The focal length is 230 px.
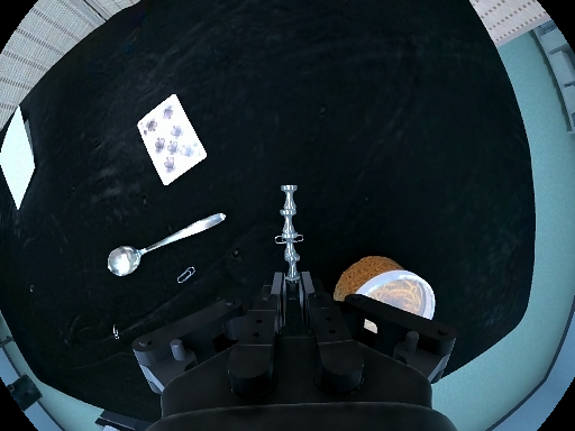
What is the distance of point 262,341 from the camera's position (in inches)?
2.66

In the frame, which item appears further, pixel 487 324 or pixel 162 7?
pixel 487 324

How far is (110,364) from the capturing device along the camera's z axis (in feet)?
0.788

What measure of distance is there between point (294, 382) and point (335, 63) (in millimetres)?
258

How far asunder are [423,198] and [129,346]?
16.87 inches

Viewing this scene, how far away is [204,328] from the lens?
0.277 feet

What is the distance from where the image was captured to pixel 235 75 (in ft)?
0.655

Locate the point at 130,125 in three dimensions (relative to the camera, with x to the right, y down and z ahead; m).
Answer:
(-0.180, -0.104, 0.204)

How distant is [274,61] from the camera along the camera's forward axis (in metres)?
0.198

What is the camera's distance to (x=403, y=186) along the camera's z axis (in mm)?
212

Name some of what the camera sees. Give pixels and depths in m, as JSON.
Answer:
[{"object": "round container", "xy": [368, 265], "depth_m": 0.197}, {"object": "white playing card", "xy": [175, 158], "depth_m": 0.207}, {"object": "silver spoon", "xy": [120, 256], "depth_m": 0.214}]

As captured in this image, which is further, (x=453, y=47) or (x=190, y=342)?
(x=453, y=47)

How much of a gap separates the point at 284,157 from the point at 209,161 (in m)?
0.074

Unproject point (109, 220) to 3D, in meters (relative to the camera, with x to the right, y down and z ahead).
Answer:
(-0.214, 0.006, 0.215)

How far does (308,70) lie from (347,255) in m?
0.194

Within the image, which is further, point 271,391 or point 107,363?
point 107,363

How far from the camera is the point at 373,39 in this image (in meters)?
0.194

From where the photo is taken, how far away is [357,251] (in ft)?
0.717
